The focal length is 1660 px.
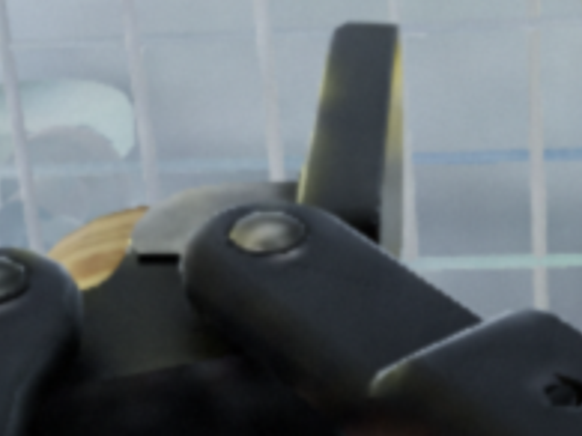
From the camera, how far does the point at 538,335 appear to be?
9.5cm

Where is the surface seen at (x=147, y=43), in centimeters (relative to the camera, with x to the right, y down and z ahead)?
(-2.8, -3.4, 33.5)

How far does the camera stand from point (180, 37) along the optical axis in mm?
334

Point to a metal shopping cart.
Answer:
(67, 150)

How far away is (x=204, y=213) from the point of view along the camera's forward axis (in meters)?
0.129

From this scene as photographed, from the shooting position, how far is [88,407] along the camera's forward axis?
11.1 centimetres

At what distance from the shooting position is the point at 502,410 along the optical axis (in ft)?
0.292

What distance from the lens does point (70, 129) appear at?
67.2 cm

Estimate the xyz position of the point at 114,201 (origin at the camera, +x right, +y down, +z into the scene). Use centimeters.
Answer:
(-6.9, -0.6, 66.9)

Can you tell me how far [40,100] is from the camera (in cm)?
73.0

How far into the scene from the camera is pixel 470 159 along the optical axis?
1.108ft
